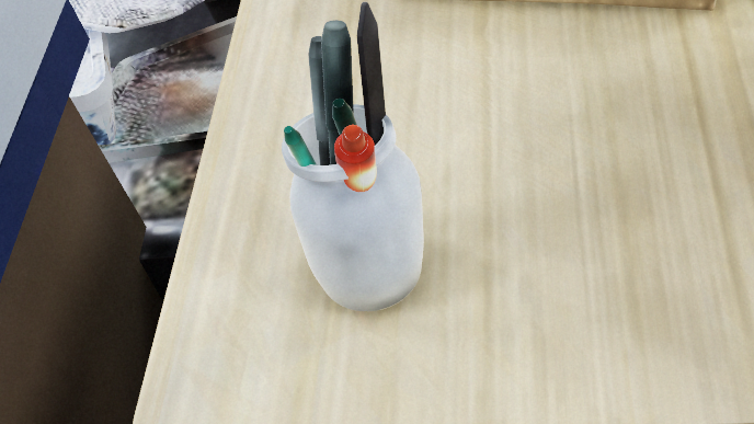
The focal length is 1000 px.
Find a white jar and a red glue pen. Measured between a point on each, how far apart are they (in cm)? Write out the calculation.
White jar: pixel (368, 275), depth ≈ 53.1 cm
Red glue pen: pixel (353, 165), depth ≈ 47.9 cm
Offset in the image plane ≈ 5.2 cm
Depth offset = 53.1 - 47.9 = 5.2 cm
Distance = √(offset in the image plane² + depth offset²) = √(5.2² + 5.2²) = 7.4 cm
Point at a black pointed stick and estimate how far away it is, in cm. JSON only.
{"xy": [375, 92], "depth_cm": 49.2}
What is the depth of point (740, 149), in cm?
60.2
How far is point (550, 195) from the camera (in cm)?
59.9
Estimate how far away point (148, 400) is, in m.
0.543
